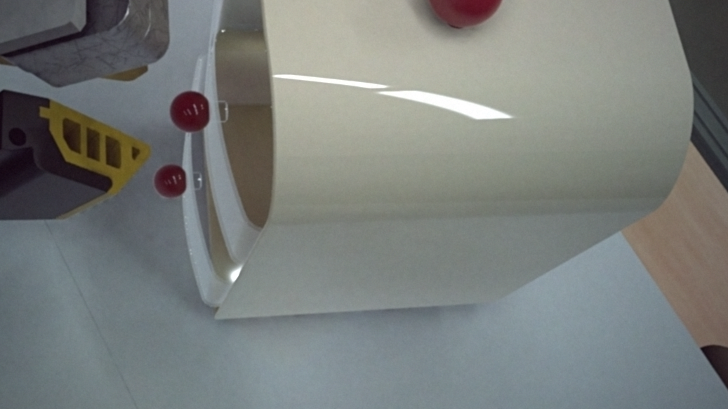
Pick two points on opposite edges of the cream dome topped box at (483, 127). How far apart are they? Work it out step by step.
Real size ~ 19.2 cm
Edge pixels: (169, 109), (690, 139)
Size in the image = sqrt((690 - 169)**2 + (139 - 109)**2) = 522 px
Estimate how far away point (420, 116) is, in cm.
27.9
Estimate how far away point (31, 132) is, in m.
0.266
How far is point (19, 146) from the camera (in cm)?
26.1
